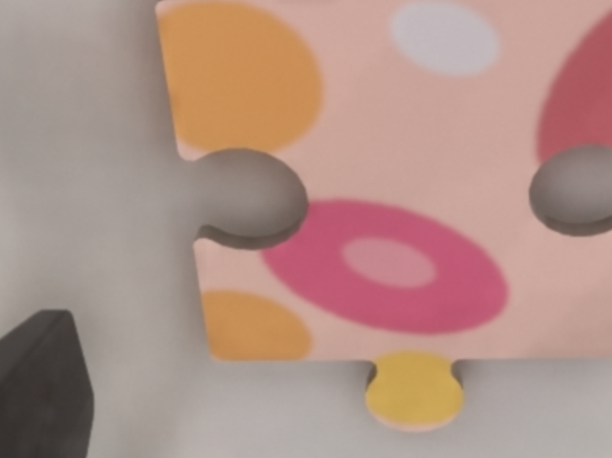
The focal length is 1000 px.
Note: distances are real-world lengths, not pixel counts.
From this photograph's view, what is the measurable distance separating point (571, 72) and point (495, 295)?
0.028m

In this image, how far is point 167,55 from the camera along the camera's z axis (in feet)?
0.306

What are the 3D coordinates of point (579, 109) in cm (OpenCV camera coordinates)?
(2.6, -1.1, 9.3)

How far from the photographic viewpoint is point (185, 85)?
0.095m

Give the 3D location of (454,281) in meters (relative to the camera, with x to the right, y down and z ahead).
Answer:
(0.016, 0.006, 0.107)

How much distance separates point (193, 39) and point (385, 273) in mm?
33

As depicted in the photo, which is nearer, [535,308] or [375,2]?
[375,2]

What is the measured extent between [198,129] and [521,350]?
44 millimetres

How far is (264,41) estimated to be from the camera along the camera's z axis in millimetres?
91

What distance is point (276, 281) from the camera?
0.359 feet

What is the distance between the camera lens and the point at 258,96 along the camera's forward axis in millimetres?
95

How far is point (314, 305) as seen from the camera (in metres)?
0.111

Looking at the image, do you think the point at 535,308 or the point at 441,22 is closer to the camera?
the point at 441,22

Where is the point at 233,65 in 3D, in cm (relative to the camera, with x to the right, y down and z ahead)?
(-0.7, -1.5, 9.3)

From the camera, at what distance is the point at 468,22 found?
88 millimetres

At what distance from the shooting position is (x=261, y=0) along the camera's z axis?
89 mm

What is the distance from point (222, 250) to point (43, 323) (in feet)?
0.067

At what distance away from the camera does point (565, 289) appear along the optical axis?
107 millimetres
